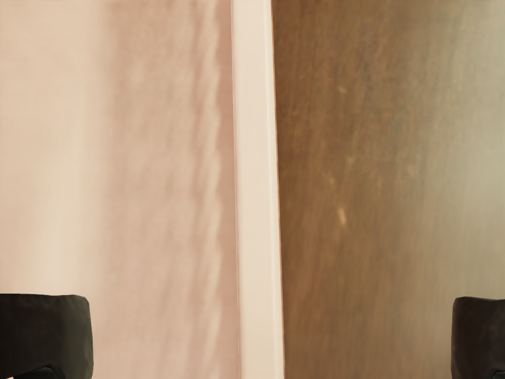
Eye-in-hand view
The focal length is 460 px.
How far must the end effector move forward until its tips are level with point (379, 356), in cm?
5.8 cm.
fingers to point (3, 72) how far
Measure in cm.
14.0 cm.
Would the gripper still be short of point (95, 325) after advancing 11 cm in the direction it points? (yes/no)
No.
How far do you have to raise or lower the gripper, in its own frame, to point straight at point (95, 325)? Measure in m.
Down 0.024 m.
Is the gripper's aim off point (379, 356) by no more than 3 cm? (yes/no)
No.
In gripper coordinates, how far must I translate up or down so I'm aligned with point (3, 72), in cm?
Up 5.9 cm.
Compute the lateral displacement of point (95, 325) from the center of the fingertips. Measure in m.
Left 0.054 m.
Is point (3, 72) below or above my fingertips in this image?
Above.
